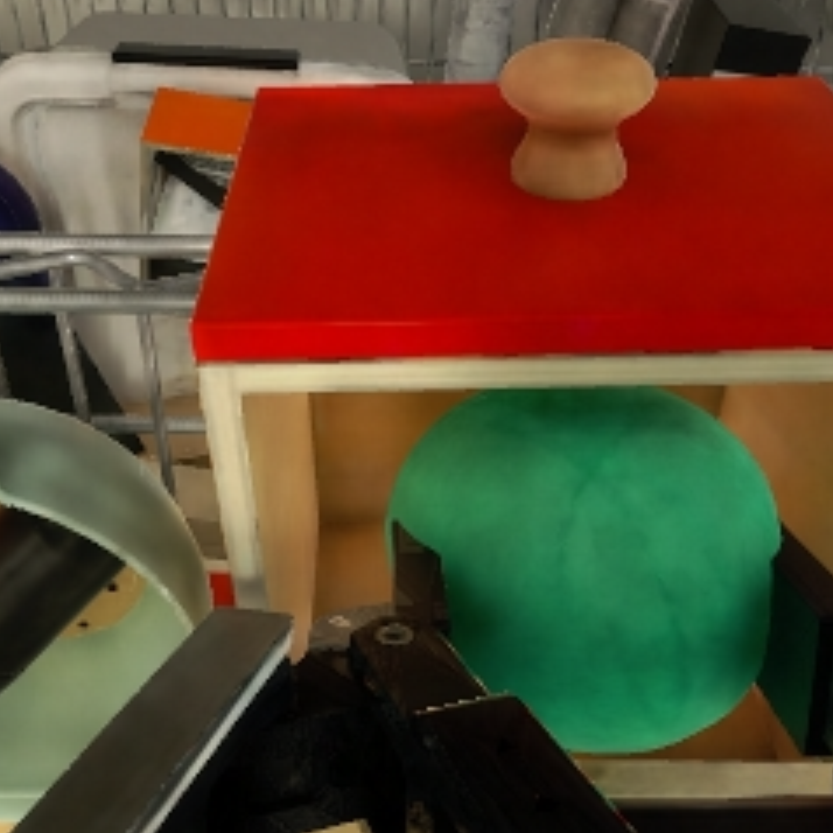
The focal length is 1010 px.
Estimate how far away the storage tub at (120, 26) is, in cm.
70.3
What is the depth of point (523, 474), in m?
0.147
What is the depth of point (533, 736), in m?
0.097
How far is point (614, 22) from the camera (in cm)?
74.0
